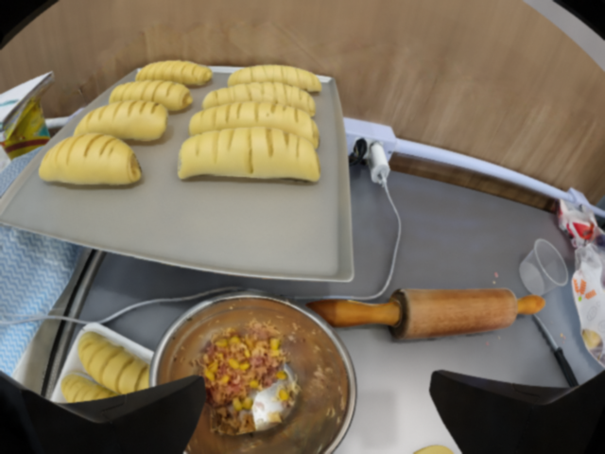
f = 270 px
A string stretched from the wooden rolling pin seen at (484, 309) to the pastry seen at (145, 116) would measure 45.4cm.
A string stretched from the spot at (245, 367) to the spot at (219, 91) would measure 31.2cm.
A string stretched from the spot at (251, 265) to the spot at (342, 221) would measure 7.7cm.
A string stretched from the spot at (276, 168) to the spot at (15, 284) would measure 33.3cm.
